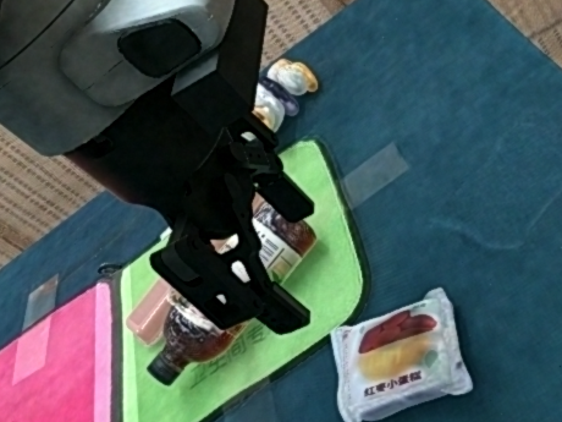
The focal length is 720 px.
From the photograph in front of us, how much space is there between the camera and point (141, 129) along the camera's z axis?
351 mm

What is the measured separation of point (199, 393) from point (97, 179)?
1.147 ft

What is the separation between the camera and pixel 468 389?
477 millimetres

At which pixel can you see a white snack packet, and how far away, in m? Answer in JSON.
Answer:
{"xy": [423, 339], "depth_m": 0.518}

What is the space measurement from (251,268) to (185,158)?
70mm

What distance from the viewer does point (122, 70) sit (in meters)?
0.325

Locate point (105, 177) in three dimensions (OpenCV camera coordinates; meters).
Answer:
(-0.083, -0.016, 0.371)

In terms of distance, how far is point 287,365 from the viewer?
62.4 cm

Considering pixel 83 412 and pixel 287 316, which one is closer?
pixel 287 316

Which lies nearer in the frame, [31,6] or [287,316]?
[31,6]

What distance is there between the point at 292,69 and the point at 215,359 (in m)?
0.361

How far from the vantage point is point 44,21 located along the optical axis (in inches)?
12.35

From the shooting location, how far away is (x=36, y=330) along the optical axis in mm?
939

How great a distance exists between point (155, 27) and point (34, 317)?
737 millimetres

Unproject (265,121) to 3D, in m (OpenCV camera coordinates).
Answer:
(-0.014, -0.097, 0.800)

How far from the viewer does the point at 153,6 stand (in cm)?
31.4

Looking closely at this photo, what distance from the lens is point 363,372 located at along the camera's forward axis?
1.746 ft
